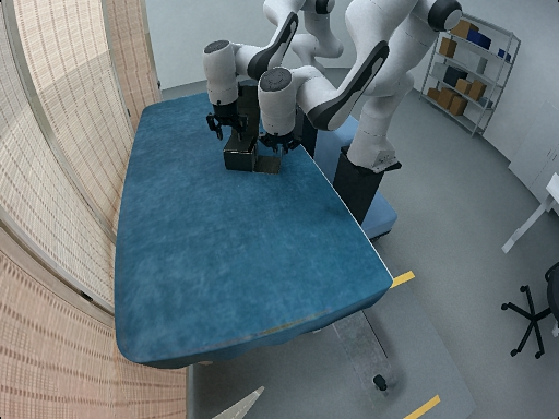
Is it the case that pixel (304, 315) is closer to the camera than pixel (316, 351)? Yes.
What distance is pixel (460, 285) from the camera at (millimeters)? Tell me briefly. 1276 millimeters or so.
Range to pixel (411, 262) (millimeters)? Tell me briefly. Somewhere near 1410 millimeters.
What distance separates pixel (216, 154) from the camera (millimeters)? Tell me briefly. That's 907 millimeters.
From this vantage point, how far off is pixel (436, 387) (millimeters)? Tell me briefly. I'd say 864 millimeters.
I'd like the distance from the camera to pixel (492, 356). In millimeters, please. Tell me briefly. I'd estimate 908 millimeters.
Determine the distance from pixel (304, 315) to pixel (216, 154). In millimeters, please. Tell me briefly. I get 678 millimeters.
